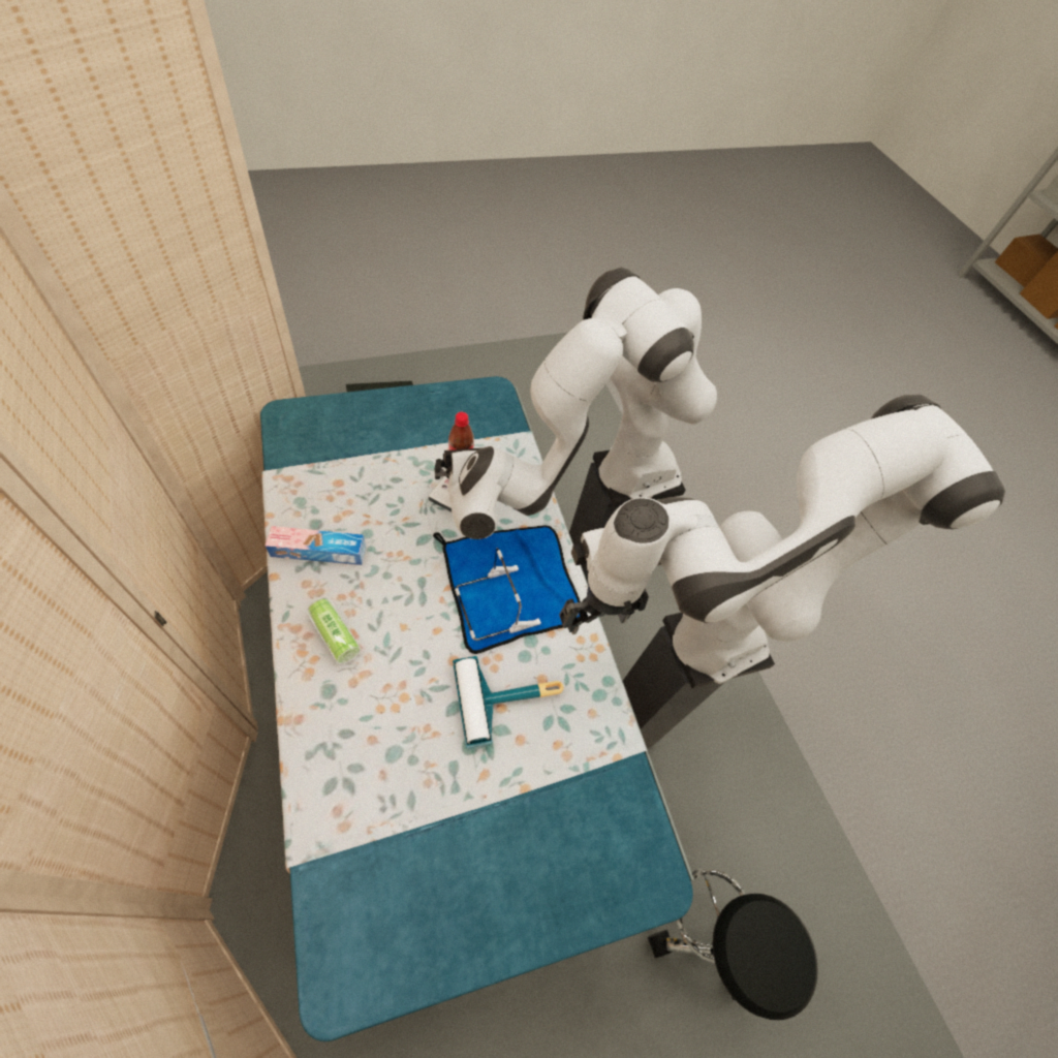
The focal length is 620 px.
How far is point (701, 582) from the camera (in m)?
0.810
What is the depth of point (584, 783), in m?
1.232
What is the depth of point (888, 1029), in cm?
166.4
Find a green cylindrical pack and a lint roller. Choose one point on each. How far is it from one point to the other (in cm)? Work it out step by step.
Green cylindrical pack: pixel (343, 639), depth ≈ 127.5 cm
Lint roller: pixel (470, 705), depth ≈ 124.0 cm
Offset in the image plane ≈ 29.5 cm
Depth offset = 127.5 - 124.0 = 3.5 cm
Total distance = √(offset in the image plane² + depth offset²) = √(29.5² + 3.5²) = 29.7 cm
